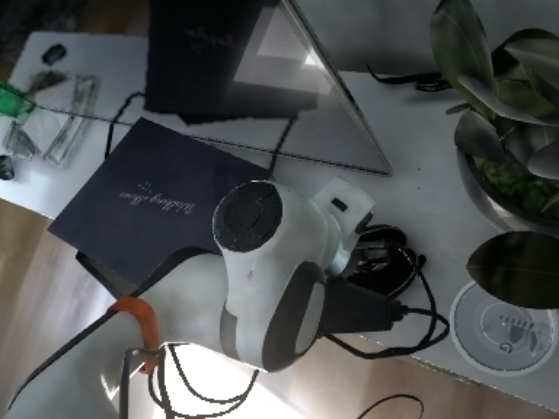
The distance from the camera to the potted plant near 530,147 is 37.4 centimeters.
Judging by eye, pixel 469,186 is 50.1 centimeters from the camera.
Judging by eye, pixel 399,274 is 72.0 centimeters from the camera.
